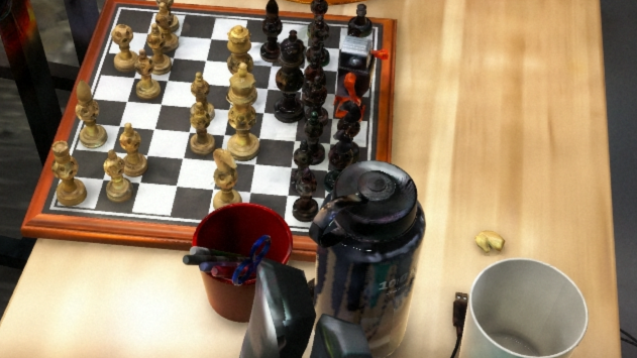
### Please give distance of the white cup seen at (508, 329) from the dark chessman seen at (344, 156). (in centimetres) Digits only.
23.4

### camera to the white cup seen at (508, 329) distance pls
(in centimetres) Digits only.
87.3

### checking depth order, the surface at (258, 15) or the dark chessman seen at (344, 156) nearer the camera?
dark chessman seen at (344, 156)

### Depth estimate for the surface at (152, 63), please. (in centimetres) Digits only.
102.3

